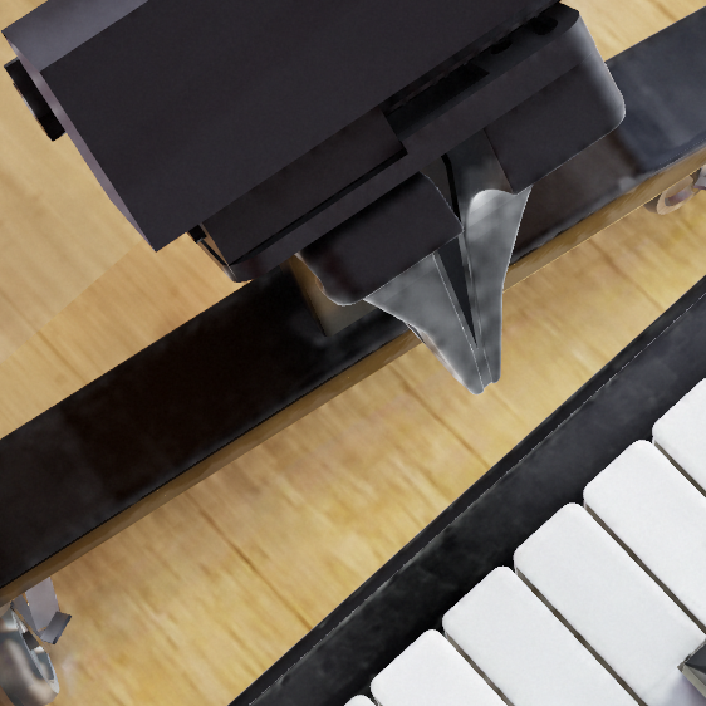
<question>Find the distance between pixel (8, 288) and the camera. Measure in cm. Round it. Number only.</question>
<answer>145</answer>
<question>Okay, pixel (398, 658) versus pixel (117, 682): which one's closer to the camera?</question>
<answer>pixel (398, 658)</answer>
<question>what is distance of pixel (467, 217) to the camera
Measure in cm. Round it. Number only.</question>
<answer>38</answer>
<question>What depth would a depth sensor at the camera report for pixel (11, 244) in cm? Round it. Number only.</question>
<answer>146</answer>
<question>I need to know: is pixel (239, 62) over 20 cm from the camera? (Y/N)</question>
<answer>Y</answer>
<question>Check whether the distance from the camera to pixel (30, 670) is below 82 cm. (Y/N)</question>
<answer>N</answer>
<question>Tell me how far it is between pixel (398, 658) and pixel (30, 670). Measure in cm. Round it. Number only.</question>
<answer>75</answer>
